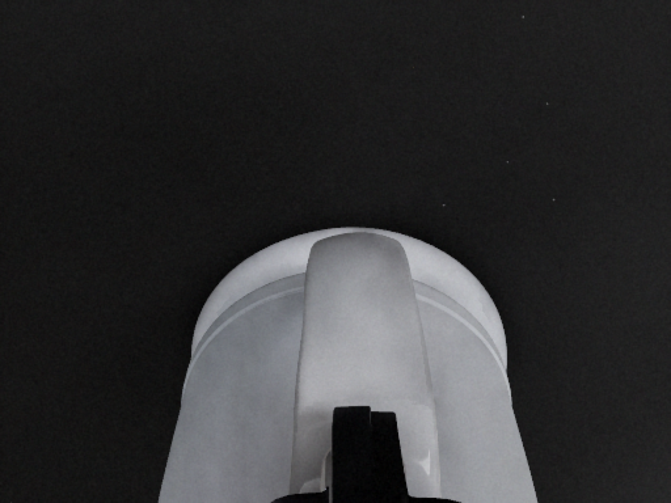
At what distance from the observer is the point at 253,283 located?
1.034ft

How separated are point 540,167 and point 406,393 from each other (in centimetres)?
16.5

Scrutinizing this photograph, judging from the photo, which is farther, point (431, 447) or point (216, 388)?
point (216, 388)

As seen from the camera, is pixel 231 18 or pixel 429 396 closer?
pixel 429 396

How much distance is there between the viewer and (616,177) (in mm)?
310

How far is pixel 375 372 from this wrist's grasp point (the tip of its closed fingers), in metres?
0.019

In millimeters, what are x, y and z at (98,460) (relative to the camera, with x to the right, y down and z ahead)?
(-115, 102, 388)

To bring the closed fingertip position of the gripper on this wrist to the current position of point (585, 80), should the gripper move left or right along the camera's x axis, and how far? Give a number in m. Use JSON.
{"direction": "right", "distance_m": 0.085}

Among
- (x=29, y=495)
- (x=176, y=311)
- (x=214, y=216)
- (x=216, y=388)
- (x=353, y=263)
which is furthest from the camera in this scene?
(x=29, y=495)

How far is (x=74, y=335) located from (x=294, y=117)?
14.2 centimetres

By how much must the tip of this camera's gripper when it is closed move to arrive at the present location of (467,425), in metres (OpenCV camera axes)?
(0.035, 0.013, 0.086)

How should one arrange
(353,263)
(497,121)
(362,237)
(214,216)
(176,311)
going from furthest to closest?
(176,311) → (214,216) → (497,121) → (362,237) → (353,263)

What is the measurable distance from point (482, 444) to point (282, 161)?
0.430 feet

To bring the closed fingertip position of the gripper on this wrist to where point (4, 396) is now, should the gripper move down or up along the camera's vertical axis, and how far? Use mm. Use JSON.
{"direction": "down", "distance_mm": 27}

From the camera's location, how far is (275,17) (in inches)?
10.96

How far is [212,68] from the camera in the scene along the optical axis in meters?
0.288

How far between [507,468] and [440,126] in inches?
5.00

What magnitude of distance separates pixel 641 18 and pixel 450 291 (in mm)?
121

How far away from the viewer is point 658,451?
1.259ft

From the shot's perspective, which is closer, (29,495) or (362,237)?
(362,237)

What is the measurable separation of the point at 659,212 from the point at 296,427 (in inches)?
8.30

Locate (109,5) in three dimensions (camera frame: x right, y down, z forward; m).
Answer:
(-0.079, -0.085, 0.276)

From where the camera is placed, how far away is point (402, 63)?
0.287 m

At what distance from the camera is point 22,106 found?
29.5cm

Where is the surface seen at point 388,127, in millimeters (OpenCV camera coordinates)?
(20, -47, 299)

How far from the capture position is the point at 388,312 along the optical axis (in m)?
0.184

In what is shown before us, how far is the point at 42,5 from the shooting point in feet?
0.907
